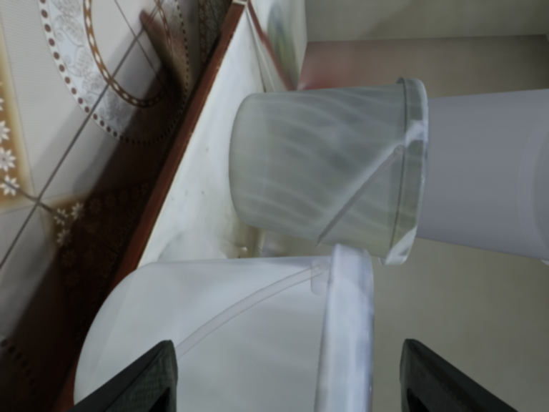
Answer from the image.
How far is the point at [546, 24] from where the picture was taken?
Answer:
Estimated at 781 millimetres.
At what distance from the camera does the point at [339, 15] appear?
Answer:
The camera is 850 millimetres from the point at [339, 15].
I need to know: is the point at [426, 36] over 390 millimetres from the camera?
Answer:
Yes
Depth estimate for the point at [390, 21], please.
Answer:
Depth: 839 millimetres.
